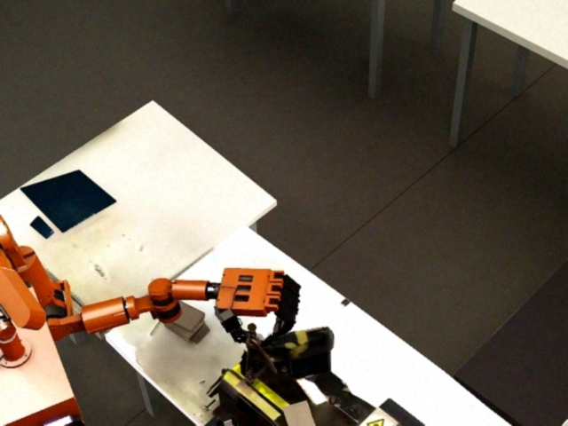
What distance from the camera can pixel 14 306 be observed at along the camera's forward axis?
1.792m

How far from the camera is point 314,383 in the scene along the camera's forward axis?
7.852 ft

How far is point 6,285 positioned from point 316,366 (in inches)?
33.89

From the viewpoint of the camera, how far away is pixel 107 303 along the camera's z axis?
2441 millimetres

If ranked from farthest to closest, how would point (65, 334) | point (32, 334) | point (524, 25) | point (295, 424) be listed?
point (524, 25) > point (65, 334) > point (295, 424) > point (32, 334)

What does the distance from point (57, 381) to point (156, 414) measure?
4.945ft

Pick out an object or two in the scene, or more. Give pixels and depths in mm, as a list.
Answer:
- dark mat (73, 208): 3008 mm

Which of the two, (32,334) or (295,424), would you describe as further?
(295,424)

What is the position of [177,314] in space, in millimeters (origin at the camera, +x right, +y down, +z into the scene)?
(-274, 260, 2482)

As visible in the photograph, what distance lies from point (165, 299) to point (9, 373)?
604 millimetres

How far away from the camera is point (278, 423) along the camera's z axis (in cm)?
232.3

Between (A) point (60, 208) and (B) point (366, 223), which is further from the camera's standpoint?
(B) point (366, 223)

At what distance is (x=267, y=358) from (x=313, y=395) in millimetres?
185

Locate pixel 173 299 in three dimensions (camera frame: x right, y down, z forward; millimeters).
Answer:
(-279, 219, 2450)

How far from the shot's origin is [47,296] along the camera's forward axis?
2402mm

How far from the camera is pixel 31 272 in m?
2.312

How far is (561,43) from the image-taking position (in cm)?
344.3

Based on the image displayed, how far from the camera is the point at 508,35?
3517 mm
